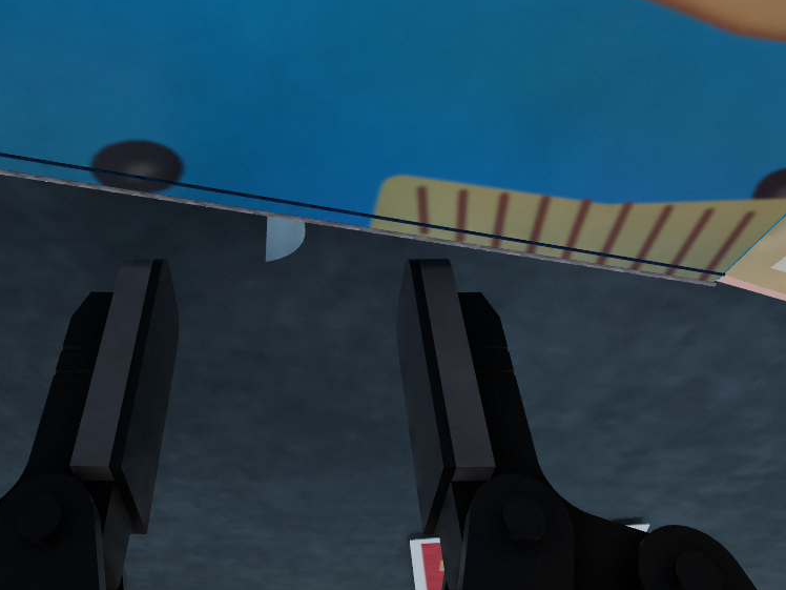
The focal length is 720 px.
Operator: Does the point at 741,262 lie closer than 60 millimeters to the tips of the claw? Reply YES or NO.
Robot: NO
